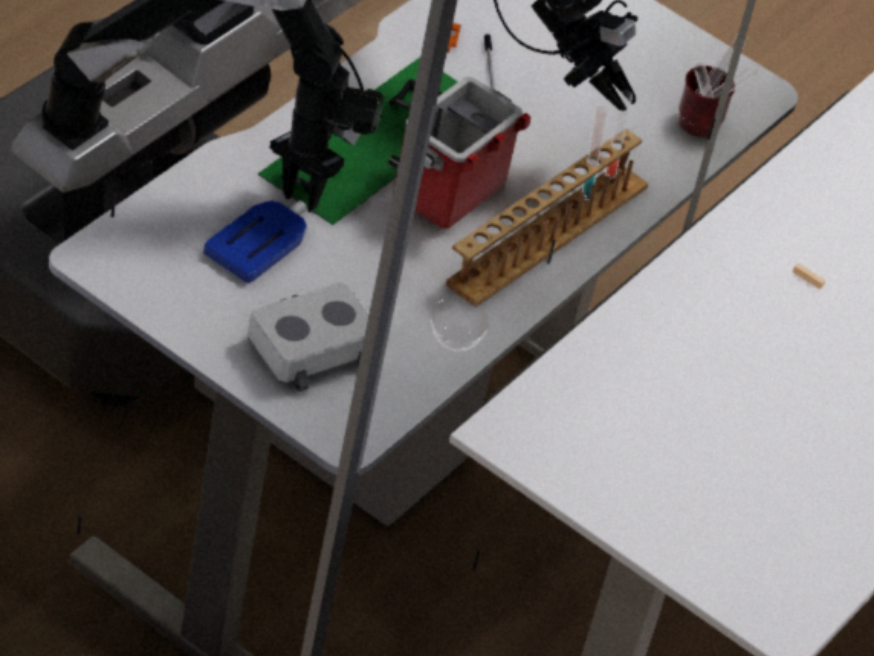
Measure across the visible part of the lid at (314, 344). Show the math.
Real size ≈ 12.3 cm
Opposite edges: (296, 295), (325, 372)
Size in the image = √((325 − 296)² + (372 − 295)²) = 82 px
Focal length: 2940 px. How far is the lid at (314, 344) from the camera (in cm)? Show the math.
Depth = focal length × real size / size in the image = 2940 × 12.3 / 82 = 441.0 cm
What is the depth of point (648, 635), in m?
4.308
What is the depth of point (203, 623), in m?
4.699
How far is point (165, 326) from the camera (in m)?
4.232
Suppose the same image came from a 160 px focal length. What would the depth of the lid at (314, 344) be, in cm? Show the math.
Depth = focal length × real size / size in the image = 160 × 12.3 / 82 = 24.0 cm
